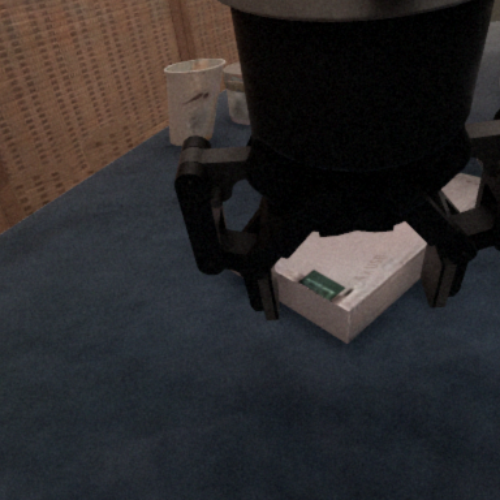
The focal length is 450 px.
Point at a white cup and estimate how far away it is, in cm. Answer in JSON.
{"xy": [202, 86], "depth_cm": 51.1}
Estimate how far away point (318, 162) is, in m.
0.134
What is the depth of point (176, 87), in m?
0.513
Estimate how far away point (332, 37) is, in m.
0.106
